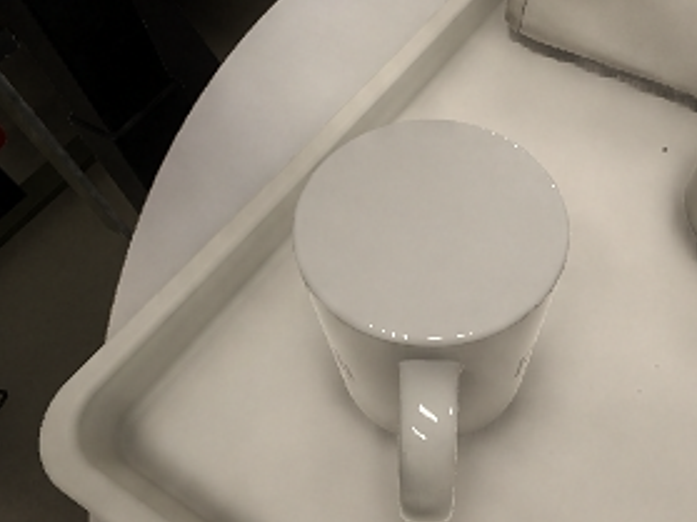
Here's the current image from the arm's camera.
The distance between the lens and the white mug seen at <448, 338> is 144mm.
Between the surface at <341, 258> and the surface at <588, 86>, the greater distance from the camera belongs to the surface at <588, 86>.
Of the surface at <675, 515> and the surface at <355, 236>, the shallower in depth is the surface at <355, 236>.
